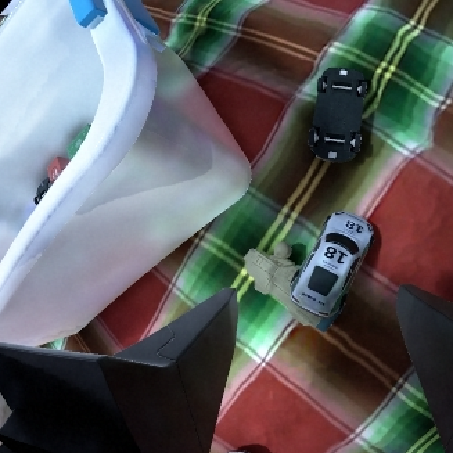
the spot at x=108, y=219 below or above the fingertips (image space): above
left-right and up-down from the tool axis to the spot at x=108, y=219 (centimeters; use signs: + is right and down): [-8.3, -2.4]
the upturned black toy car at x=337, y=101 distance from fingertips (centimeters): 11.8
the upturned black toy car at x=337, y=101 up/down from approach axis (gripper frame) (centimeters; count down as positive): -7.3
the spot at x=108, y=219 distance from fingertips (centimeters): 8.9
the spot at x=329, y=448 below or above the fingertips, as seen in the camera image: below
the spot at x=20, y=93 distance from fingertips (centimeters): 24.7
